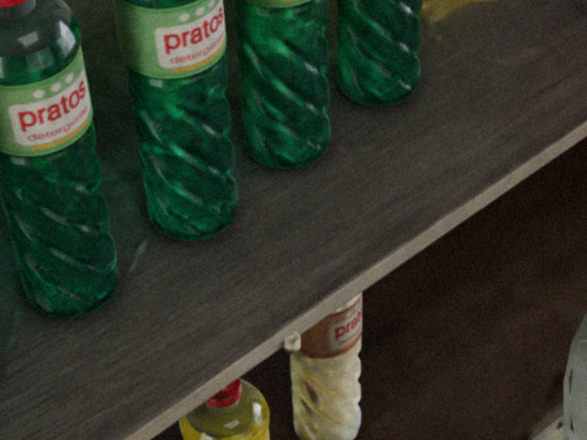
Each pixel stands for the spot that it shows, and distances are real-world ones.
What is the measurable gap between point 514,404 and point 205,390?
0.49 meters

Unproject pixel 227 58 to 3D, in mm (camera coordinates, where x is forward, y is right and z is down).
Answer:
(1004, -48, -118)

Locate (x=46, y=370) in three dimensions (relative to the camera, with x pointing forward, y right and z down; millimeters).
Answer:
(805, -145, 88)

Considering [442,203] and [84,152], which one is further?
[442,203]

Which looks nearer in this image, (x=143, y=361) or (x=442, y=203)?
(x=143, y=361)

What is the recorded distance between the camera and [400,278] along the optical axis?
132.7cm

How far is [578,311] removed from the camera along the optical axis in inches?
50.78

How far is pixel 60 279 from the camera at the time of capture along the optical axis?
80.4 centimetres

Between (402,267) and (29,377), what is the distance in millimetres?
597

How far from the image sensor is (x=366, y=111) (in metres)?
0.96

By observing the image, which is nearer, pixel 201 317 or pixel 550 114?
pixel 201 317

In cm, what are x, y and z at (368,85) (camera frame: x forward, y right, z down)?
(94.7, 5.2, -9.3)

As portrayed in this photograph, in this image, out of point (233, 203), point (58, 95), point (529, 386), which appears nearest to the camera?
point (58, 95)

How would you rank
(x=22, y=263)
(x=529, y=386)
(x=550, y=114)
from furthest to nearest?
1. (x=529, y=386)
2. (x=550, y=114)
3. (x=22, y=263)

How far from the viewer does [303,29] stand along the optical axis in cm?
83.5

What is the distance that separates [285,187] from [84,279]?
163 millimetres

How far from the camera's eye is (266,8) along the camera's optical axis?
821mm

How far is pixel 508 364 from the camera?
1249 millimetres

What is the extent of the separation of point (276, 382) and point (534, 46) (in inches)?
16.24

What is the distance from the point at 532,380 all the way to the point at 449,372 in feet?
0.24

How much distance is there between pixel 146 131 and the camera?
81.4 centimetres

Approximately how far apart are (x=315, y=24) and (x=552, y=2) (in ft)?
0.90

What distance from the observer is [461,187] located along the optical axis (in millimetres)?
900
